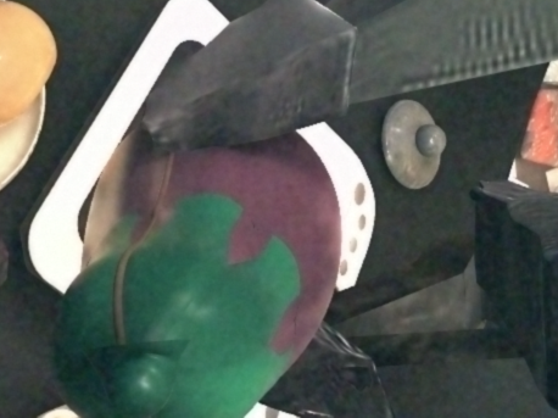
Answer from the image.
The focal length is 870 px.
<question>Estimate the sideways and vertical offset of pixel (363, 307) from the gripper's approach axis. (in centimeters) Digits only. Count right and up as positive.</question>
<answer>[2.3, -3.4]</answer>
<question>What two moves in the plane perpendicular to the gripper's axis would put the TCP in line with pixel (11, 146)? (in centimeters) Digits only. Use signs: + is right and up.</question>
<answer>[-10.0, -9.2]</answer>
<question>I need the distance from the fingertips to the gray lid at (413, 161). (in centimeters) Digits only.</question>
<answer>42.4</answer>
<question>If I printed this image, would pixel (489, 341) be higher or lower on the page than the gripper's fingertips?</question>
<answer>lower</answer>
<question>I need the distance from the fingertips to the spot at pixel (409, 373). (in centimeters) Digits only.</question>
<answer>4.4</answer>
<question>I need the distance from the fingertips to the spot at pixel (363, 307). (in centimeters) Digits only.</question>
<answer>4.9</answer>
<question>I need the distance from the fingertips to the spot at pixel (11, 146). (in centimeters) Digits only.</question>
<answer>26.8</answer>
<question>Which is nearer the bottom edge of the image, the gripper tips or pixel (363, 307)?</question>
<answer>pixel (363, 307)</answer>
